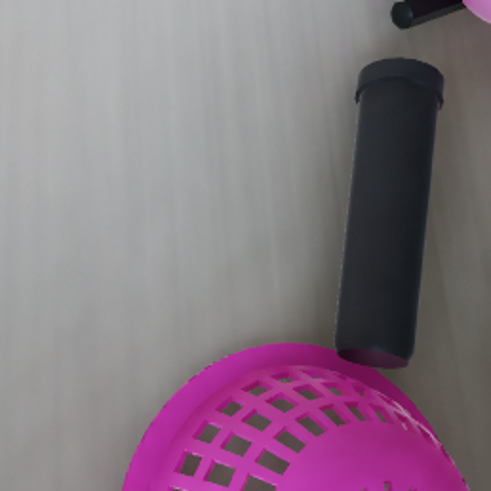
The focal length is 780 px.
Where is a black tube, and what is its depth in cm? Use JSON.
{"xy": [366, 316], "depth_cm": 15.3}
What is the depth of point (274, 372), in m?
0.152
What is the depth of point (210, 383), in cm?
15.1
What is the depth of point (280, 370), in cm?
15.3
